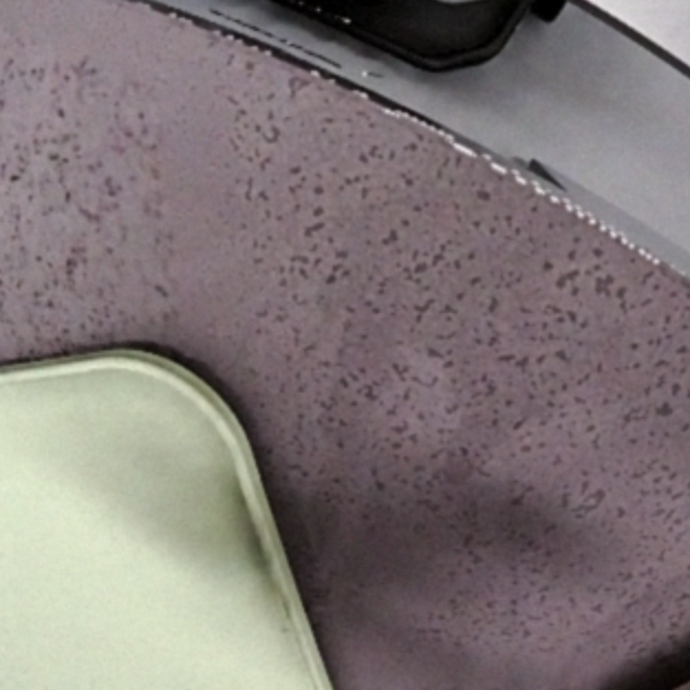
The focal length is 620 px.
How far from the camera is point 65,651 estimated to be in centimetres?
25.0

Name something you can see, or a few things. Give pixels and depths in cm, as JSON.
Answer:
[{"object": "light green rectangular tray", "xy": [139, 503], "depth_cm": 19.6}]

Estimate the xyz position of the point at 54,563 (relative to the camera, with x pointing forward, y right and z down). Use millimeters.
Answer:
(222, -116, 92)

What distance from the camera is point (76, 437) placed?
191mm

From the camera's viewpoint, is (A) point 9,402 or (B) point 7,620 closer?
(A) point 9,402

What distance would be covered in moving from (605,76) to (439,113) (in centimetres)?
26.1

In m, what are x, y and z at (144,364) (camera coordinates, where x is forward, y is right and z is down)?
(0.158, -0.053, 0.006)

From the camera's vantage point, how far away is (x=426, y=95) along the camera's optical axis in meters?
0.864

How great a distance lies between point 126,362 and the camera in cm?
15.9

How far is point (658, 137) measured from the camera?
0.815 m

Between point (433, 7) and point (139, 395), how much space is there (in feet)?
2.126

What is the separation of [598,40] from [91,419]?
0.882 m

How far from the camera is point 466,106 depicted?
0.859 metres

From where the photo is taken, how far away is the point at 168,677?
0.236m

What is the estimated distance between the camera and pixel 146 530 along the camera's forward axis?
20.1 centimetres

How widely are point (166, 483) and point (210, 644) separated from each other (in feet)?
0.259
